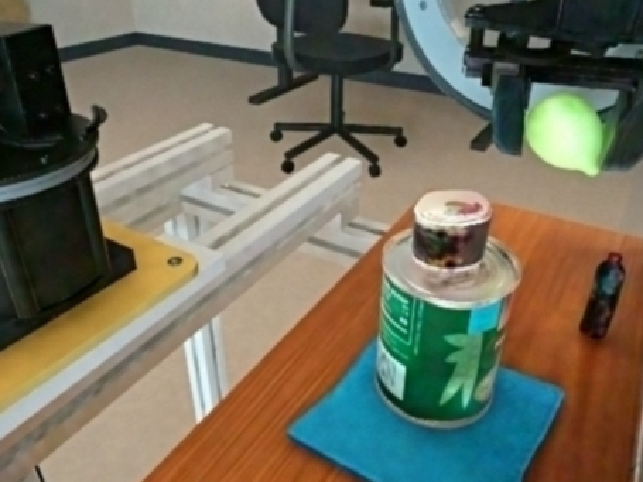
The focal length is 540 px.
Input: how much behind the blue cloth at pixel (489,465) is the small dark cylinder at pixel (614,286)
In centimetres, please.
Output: 6.1cm
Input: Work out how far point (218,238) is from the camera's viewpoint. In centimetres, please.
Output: 38.4cm
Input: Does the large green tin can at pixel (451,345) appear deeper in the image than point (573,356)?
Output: No
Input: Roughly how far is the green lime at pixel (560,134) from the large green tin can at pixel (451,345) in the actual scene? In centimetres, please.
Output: 10.9cm
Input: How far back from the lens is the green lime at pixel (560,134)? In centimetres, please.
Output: 24.6cm
